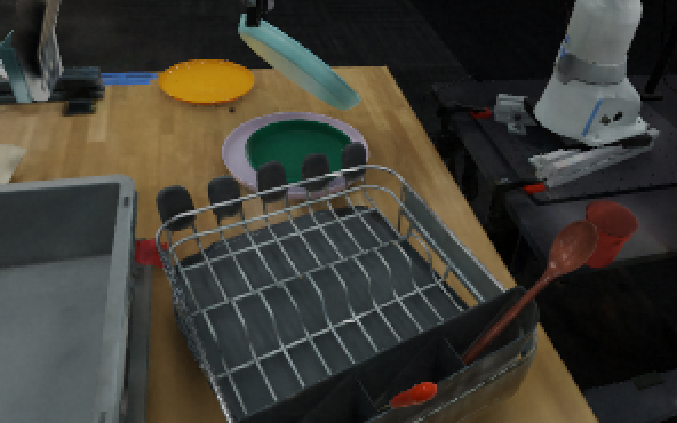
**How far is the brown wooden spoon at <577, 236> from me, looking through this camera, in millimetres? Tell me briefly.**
Roughly 505 millimeters.

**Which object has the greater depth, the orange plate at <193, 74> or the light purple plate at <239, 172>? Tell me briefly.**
I think the orange plate.

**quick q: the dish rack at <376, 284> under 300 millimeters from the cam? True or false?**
False.

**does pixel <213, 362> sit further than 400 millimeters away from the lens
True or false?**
True.

